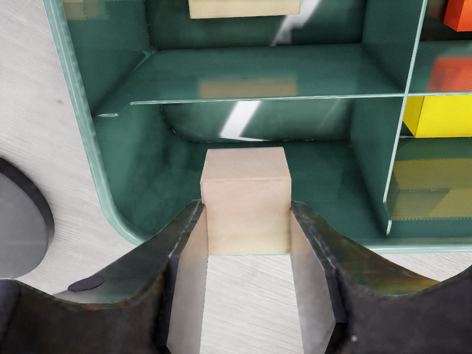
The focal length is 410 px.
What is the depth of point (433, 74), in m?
0.165
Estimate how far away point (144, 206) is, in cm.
18.8
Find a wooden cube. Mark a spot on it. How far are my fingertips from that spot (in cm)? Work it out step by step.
Where the fingertips would meet: pixel (246, 195), depth ≈ 14.2 cm
Wooden cube: pixel (231, 192), depth ≈ 13.4 cm
Forward = object depth − fingertip depth = 13.4 − 14.2 = -0.8 cm
Right of the fingertips ≈ -0.5 cm
Down from the fingertips ≈ -0.1 cm
Distance = √(forward² + right² + down²) = √((-0.8)² + (-0.5)² + (-0.1)²) = 0.9 cm
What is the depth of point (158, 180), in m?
0.203
